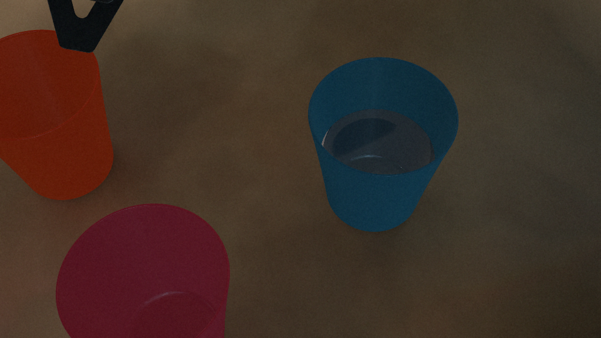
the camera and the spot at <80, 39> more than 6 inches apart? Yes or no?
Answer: Yes
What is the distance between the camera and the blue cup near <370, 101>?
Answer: 16.2 inches
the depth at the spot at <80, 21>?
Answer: 12.3 inches
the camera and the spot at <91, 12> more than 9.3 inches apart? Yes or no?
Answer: Yes
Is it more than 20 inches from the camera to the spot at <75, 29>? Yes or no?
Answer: No
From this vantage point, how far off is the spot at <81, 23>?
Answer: 12.3 inches
